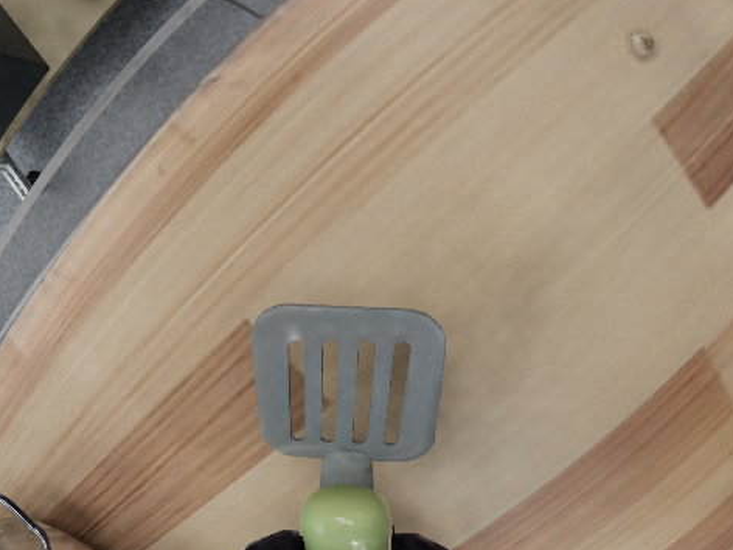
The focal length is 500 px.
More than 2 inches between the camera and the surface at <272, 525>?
yes
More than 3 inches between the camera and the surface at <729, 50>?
yes
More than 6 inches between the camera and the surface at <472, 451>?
no
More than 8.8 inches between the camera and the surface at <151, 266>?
no
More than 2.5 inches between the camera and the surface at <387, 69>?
yes
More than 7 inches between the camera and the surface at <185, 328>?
no
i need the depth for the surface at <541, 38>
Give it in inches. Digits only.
4.1
